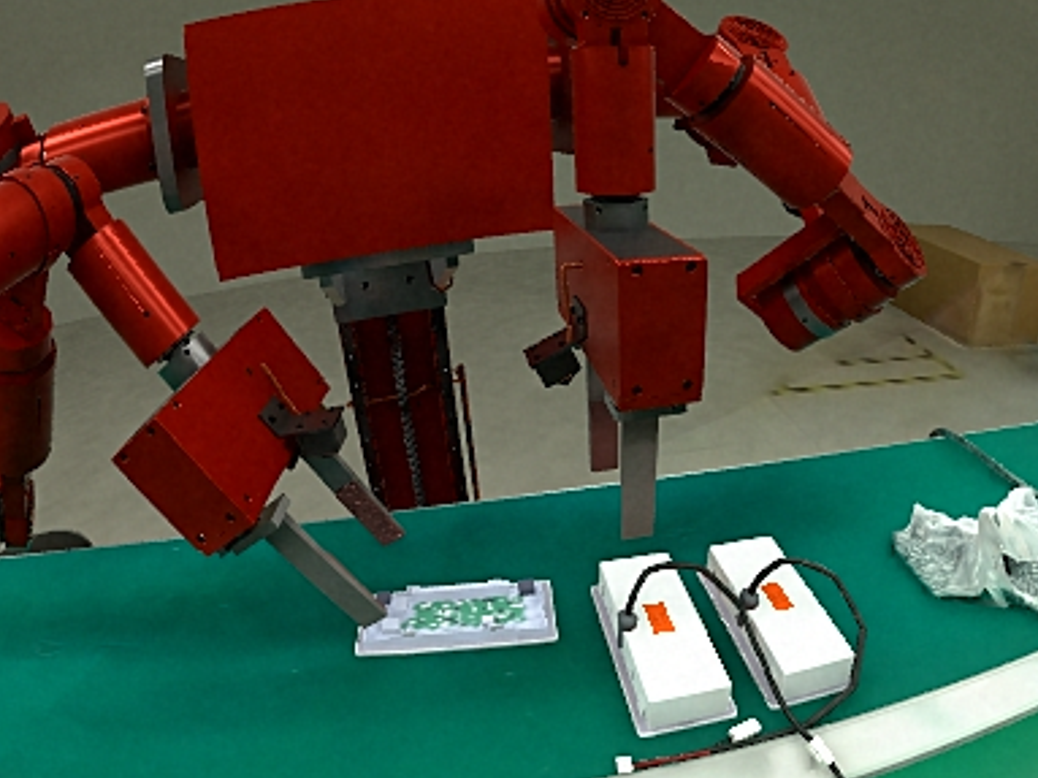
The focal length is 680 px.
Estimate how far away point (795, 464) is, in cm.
63.3
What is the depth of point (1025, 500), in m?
0.443
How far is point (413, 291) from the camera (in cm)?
79.3
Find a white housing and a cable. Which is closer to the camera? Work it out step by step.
White housing: pixel (665, 635), depth ≈ 40.9 cm
Cable: pixel (819, 754), depth ≈ 33.5 cm
Depths: 33.5 < 40.9
Closer: cable
